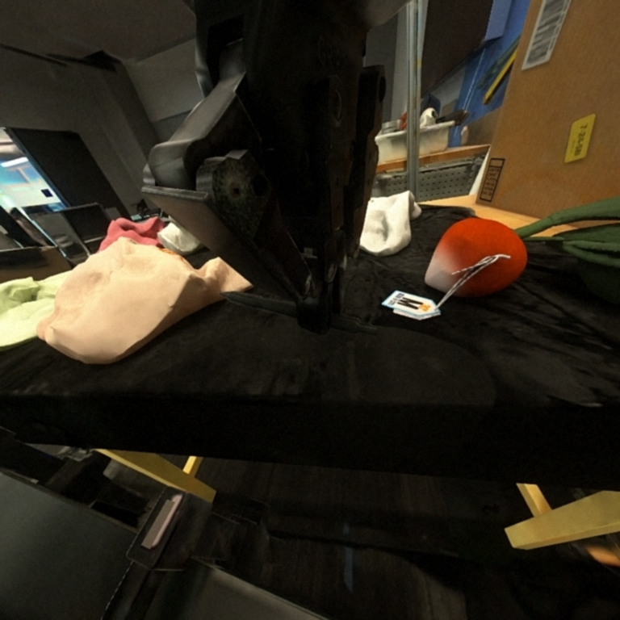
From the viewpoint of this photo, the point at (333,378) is 6.1 in away.
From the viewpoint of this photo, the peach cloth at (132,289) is 8.6 in away.
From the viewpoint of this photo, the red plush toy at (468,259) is 6.8 in away.
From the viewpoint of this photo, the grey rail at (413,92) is 30.7 in away.
